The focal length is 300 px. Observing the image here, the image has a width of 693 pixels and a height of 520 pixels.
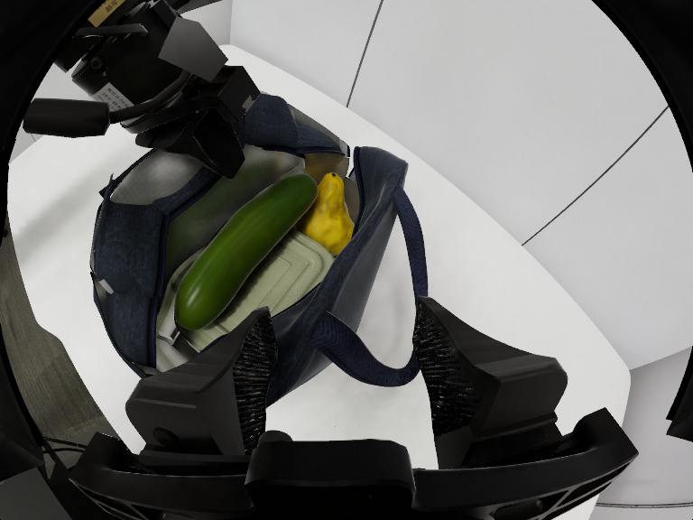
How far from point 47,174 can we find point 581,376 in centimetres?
94.2

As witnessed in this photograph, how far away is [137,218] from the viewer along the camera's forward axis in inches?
6.09

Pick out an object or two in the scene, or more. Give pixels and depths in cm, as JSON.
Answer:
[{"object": "green cucumber", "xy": [212, 296], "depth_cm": 19.2}]

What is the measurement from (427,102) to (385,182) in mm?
296

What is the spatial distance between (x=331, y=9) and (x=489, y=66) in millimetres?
281

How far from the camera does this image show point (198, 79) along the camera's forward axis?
113 mm

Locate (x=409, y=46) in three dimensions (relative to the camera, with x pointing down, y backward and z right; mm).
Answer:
(-317, -358, 93)

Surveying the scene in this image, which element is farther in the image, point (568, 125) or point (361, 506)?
point (568, 125)

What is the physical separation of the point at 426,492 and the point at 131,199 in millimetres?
199

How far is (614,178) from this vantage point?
0.904 feet

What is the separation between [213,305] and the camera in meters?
0.193

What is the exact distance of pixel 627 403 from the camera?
1.153ft

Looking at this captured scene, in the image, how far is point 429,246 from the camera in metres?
0.393

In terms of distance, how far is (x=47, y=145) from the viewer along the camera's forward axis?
1.067ft

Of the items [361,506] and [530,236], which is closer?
[361,506]

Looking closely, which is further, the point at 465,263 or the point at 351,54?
the point at 351,54

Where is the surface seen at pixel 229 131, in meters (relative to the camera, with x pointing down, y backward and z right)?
(-0.087, -0.179, -0.079)

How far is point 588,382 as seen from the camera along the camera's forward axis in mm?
349
